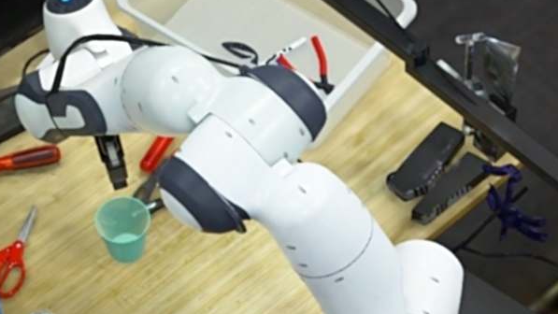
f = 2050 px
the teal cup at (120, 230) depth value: 303 cm
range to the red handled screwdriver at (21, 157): 309 cm
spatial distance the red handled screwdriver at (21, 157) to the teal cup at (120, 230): 19 cm
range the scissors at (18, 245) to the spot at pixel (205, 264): 28 cm
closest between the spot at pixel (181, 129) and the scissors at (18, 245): the spot at pixel (181, 129)
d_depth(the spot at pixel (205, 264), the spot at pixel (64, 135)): 41 cm
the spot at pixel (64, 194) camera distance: 308 cm
